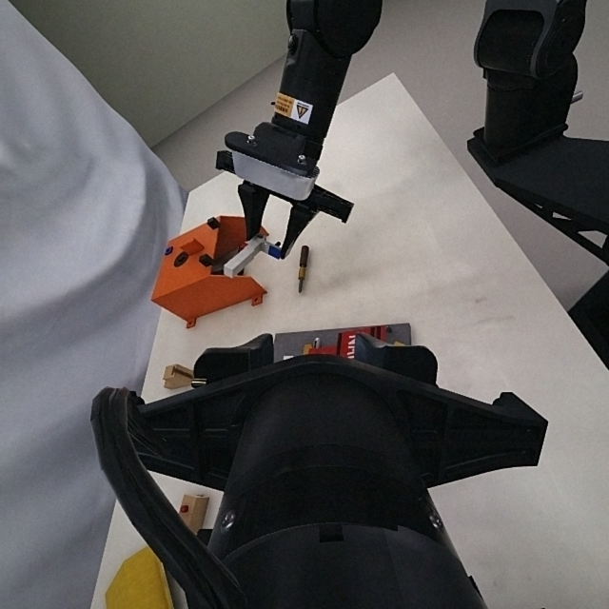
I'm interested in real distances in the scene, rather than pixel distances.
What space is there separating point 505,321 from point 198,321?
21.43 inches

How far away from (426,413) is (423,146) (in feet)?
1.993

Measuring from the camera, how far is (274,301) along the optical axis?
552mm

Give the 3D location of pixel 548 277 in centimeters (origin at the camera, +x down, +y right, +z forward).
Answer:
(-9.7, 87.2, 104.8)

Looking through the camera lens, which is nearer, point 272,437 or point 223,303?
point 272,437

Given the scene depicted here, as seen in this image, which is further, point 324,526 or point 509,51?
point 509,51

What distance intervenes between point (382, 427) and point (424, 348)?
0.177 feet

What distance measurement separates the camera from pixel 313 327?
480mm

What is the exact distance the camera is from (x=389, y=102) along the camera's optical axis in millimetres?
701

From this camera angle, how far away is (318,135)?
0.941ft

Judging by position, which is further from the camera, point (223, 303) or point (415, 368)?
point (223, 303)

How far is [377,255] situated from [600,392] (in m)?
0.314

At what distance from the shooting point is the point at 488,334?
355 mm

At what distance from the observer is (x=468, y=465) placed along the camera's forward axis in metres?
0.113

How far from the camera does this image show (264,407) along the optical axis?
0.305 ft

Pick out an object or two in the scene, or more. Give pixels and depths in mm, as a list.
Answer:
- hood [175,280]: 567 mm
- contact block [184,378]: 523 mm

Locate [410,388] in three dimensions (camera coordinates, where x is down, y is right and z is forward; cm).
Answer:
(2.9, 3.7, 10.2)

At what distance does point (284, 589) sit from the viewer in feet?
0.140
